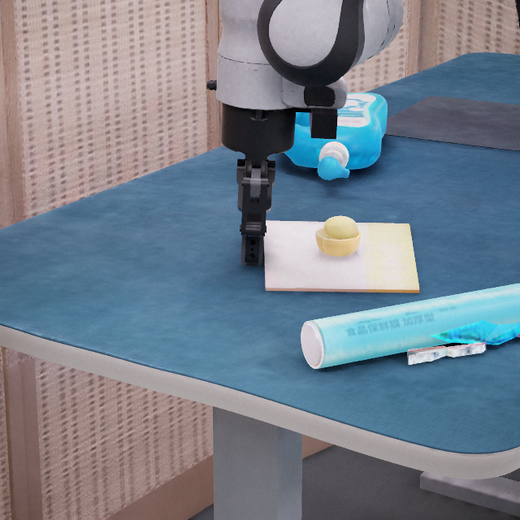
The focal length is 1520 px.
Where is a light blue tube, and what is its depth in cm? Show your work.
Location: (484, 311)
Opposite edges: (408, 303), (419, 363)
Size in the image = sqrt((419 - 408)^2 + (363 - 303)^2) = 61 px
Physical size ≈ 5.5 cm
Distance = focal length * physical size / size in the image = 1520 * 5.5 / 61 = 137.0 cm
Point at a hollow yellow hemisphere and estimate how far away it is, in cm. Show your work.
Location: (338, 250)
Opposite edges: (316, 240), (359, 244)
Size in the image = sqrt((359 - 316)^2 + (244 - 240)^2) = 43 px
Physical size ≈ 4.4 cm
Distance = focal length * physical size / size in the image = 1520 * 4.4 / 43 = 155.5 cm
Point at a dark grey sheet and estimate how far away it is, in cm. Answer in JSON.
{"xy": [497, 118], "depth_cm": 214.1}
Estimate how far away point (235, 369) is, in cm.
130.9
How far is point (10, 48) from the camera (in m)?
2.014
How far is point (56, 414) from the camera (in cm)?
223.9
